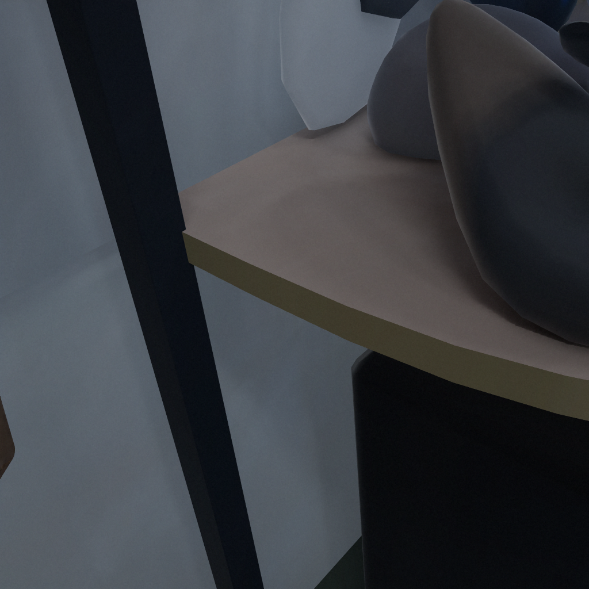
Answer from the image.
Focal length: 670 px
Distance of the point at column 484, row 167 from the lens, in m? 0.319
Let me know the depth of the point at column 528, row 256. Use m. 0.305
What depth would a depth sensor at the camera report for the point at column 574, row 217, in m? 0.312
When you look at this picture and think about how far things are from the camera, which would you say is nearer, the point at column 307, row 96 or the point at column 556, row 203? point at column 556, row 203
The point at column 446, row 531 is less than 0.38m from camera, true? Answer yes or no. No
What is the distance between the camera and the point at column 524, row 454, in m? 0.582
